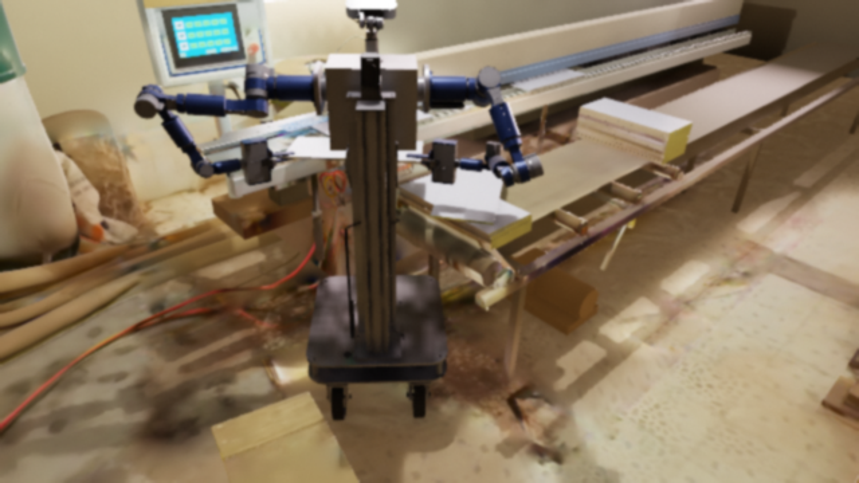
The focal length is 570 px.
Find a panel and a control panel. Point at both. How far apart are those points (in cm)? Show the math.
Panel: pixel (611, 106), depth ~ 301.9 cm
Control panel: pixel (253, 12), depth ~ 224.3 cm
Difference across the image ~ 165.8 cm
Depth difference = 301.9 - 224.3 = 77.6 cm
Straight-line distance = sqrt(difference across the image**2 + depth difference**2) = sqrt(165.8**2 + 77.6**2) = 183.1 cm
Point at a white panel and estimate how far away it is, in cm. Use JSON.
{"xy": [308, 152], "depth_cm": 211.3}
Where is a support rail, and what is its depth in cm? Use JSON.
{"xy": [561, 93], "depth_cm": 316.8}
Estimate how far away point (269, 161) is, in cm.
201.2
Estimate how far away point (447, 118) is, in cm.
267.7
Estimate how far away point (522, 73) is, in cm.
306.6
